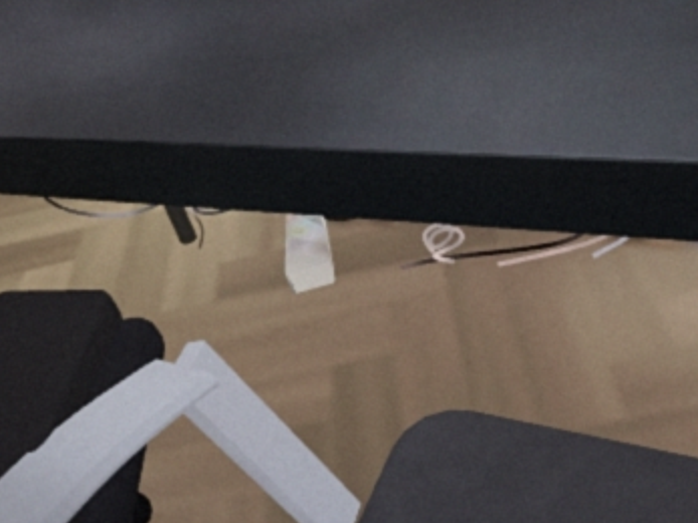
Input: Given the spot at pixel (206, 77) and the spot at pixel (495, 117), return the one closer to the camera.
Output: The spot at pixel (495, 117).
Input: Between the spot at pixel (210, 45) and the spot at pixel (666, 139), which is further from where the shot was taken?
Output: The spot at pixel (210, 45).
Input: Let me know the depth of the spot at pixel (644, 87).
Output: 410 mm.
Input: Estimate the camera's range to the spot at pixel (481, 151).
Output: 403 mm.
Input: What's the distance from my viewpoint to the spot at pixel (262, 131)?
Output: 461 mm.
